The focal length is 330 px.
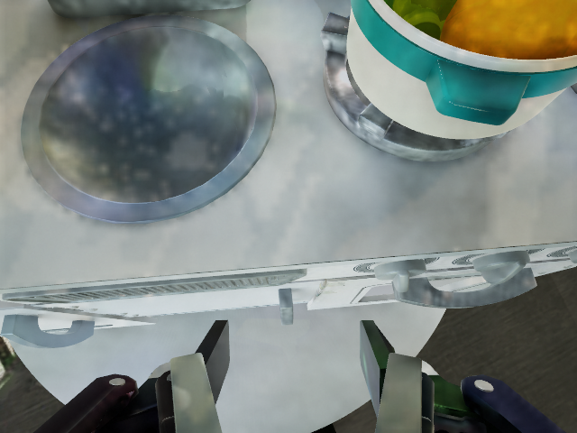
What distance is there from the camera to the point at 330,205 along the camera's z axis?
19.9 centimetres

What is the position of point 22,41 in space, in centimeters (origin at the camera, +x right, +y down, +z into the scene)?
(-19.5, -12.7, 24.3)

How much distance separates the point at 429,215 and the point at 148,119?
0.237 meters

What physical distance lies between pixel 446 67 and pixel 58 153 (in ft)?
0.781

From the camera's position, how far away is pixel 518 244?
19.2 centimetres

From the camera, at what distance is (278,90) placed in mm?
228

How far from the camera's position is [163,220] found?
7.70 inches

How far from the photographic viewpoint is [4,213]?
197 mm

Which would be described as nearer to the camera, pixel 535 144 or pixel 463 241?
pixel 463 241

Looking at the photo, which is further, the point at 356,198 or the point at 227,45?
the point at 227,45

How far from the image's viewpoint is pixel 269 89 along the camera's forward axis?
0.743ft

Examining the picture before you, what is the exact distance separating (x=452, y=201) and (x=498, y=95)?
0.280ft

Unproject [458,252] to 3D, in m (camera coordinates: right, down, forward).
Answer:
(0.098, 0.021, 0.191)

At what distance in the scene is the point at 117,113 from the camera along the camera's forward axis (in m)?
0.272

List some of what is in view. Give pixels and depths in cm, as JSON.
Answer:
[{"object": "round cream container", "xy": [416, 66], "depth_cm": 14.2}]

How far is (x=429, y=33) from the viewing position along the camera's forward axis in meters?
0.162

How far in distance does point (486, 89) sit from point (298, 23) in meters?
0.171
